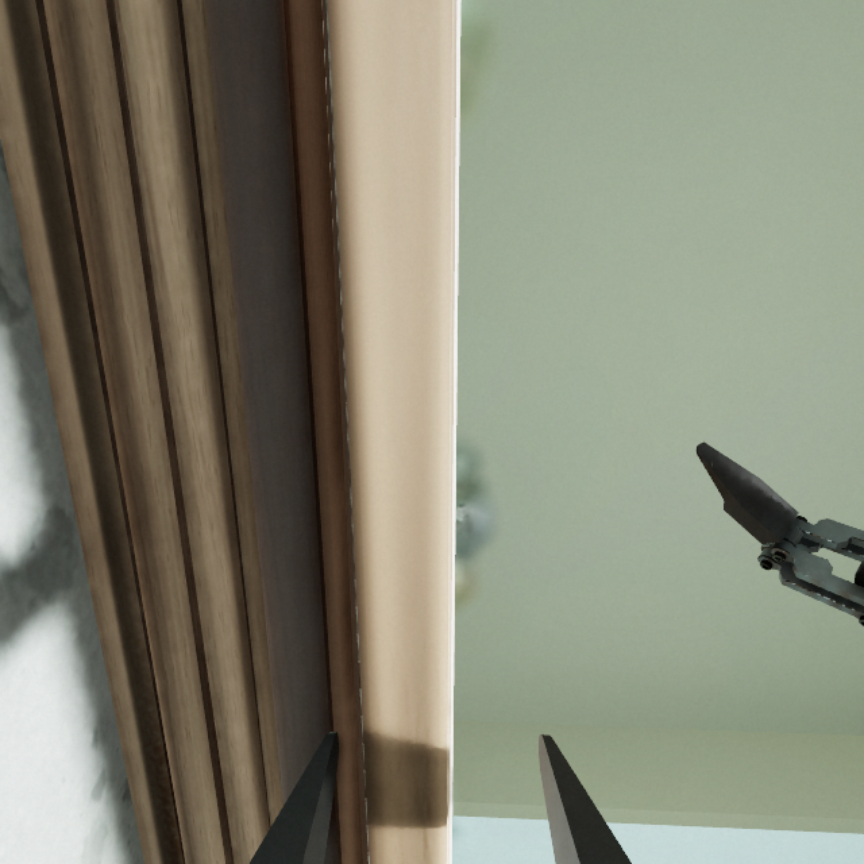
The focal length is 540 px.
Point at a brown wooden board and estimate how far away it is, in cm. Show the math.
Pixel: (415, 361)
Edges: (346, 431), (455, 431)
Span in pixels = 455 - 346 = 109 px
Physical span ≈ 1.5 cm
Depth = focal length · physical span / span in pixels = 540 · 1.5 / 109 = 7.4 cm
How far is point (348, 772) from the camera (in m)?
0.155
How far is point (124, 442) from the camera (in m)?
0.139
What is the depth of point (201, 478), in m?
0.143
